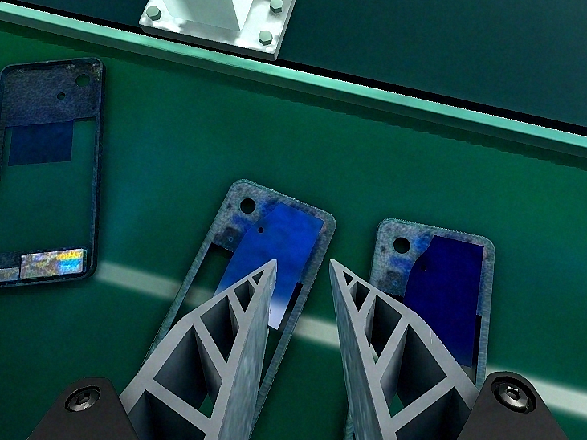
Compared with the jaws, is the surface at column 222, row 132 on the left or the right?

left

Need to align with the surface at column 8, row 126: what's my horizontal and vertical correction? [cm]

22 centimeters to the left, 1 centimeter up

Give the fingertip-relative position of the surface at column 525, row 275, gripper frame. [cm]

14 centimeters to the right, 7 centimeters down, 9 centimeters forward

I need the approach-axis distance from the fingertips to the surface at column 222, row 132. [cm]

approximately 15 centimeters

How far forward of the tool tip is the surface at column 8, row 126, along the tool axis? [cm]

approximately 16 centimeters

